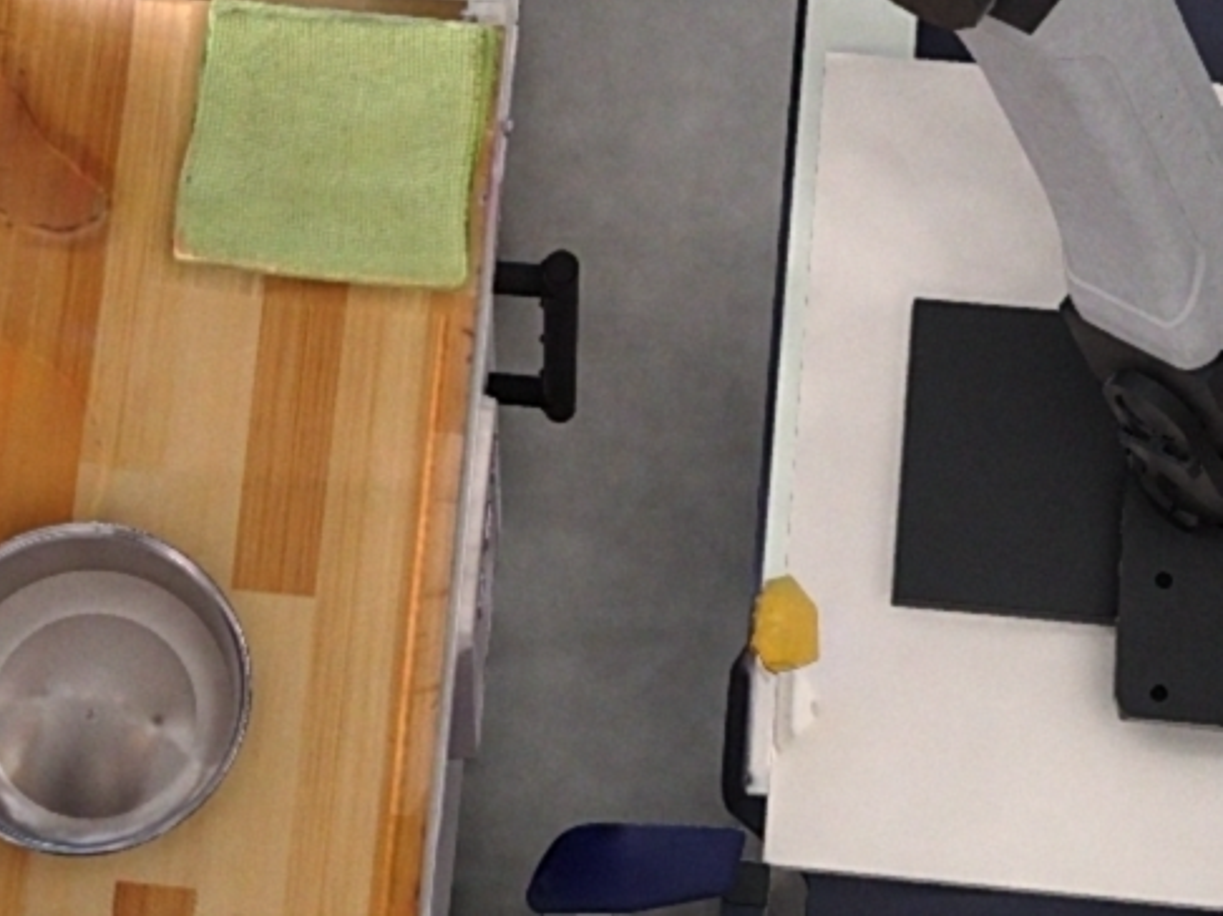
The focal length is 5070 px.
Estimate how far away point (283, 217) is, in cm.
182.9
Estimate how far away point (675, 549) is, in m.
2.338
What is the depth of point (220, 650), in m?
1.779
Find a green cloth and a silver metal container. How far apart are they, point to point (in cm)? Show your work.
Green cloth: pixel (391, 172), depth ≈ 183.4 cm
Silver metal container: pixel (91, 673), depth ≈ 179.0 cm
Gap in the image plane ≈ 20.7 cm
Depth gap = 183.4 − 179.0 = 4.4 cm
Total distance = √(gap in the image plane² + depth gap²) = √(20.7² + 4.4²) = 21.2 cm
